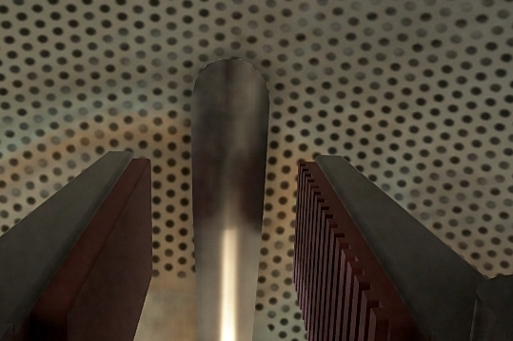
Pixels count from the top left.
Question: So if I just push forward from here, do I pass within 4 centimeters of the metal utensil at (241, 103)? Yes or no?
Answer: yes

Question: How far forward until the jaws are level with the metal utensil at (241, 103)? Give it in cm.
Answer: about 2.5 centimeters

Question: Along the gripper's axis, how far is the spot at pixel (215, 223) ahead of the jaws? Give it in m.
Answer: about 0.022 meters

